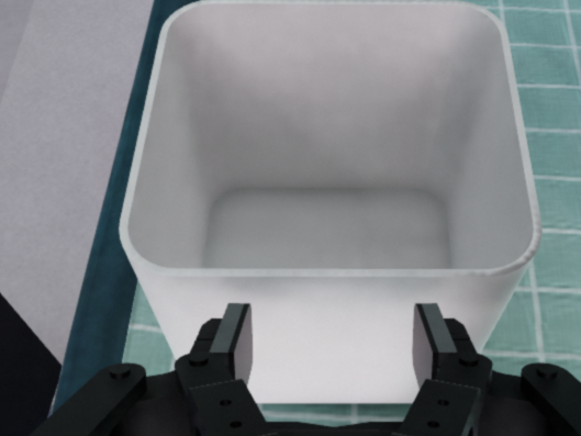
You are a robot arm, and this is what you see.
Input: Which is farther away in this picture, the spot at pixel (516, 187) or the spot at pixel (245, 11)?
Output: The spot at pixel (245, 11)
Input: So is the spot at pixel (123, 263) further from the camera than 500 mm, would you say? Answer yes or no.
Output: No
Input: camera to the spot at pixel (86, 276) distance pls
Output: 395 mm
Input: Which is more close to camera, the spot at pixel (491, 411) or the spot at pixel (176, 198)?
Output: The spot at pixel (491, 411)
